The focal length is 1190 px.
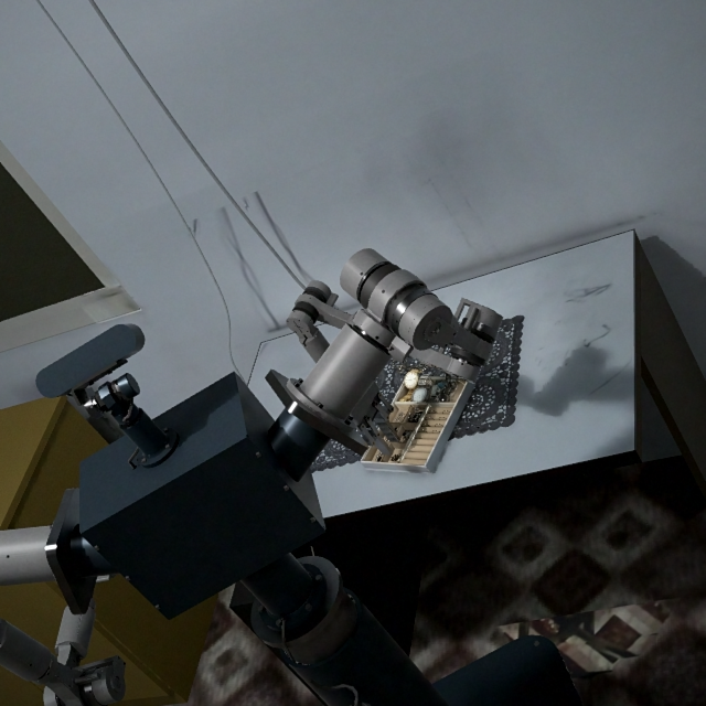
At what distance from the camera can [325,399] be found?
65.35 inches

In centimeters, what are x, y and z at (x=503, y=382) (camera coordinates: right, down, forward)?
(28.8, 5.6, 226.3)

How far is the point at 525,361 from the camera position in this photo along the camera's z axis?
7.461ft

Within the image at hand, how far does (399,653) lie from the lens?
1.98m

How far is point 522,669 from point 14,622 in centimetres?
133.1

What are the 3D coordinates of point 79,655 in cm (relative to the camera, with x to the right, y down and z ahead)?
(-48.2, 53.4, 209.1)

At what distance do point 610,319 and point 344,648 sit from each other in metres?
0.82

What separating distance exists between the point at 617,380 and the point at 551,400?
0.414 ft

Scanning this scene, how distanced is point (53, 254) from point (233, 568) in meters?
1.48

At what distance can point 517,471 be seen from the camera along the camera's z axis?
2.08 m

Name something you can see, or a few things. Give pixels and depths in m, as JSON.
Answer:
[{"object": "dark grey lace mat", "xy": [496, 403], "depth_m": 2.228}]

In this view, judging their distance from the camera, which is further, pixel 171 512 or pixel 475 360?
pixel 475 360

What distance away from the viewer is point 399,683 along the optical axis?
77.00 inches

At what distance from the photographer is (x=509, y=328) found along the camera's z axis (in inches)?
93.22

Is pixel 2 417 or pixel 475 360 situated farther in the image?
pixel 2 417

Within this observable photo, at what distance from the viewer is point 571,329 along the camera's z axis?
2.27m

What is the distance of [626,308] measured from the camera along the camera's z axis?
7.338 feet

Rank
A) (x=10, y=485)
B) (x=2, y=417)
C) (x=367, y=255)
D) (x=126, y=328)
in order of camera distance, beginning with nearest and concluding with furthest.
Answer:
(x=126, y=328)
(x=367, y=255)
(x=10, y=485)
(x=2, y=417)
